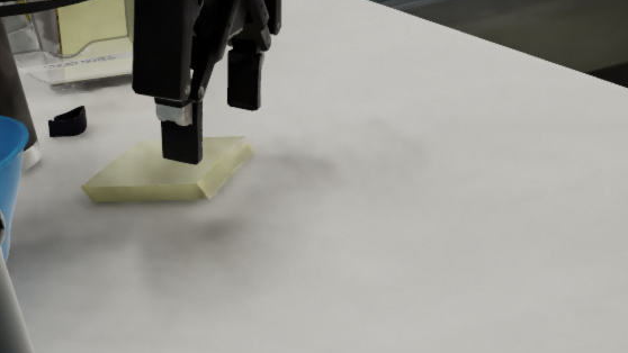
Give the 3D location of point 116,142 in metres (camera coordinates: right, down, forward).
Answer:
(-0.144, -0.025, 0.597)

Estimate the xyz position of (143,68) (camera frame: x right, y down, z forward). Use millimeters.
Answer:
(-84, -53, 401)

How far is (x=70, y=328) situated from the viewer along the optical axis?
1.153 ft

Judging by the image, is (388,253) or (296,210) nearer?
(388,253)

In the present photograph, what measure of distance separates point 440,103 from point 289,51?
26.2cm

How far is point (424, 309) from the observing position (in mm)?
322

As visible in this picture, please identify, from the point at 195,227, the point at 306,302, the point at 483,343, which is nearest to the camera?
the point at 483,343

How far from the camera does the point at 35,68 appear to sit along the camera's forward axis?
69.2 cm

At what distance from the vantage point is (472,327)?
1.001 feet

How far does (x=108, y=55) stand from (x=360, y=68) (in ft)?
0.698

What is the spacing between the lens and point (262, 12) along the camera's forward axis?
0.480 m

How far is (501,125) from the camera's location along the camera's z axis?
505mm

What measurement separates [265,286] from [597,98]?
0.921 feet

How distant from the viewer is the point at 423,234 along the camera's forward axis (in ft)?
1.256

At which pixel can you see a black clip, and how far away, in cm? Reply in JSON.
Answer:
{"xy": [63, 128], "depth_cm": 62.6}

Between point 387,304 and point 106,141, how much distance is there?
0.338m

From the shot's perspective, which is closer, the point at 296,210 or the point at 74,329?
the point at 74,329

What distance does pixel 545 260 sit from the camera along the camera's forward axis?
1.125 feet
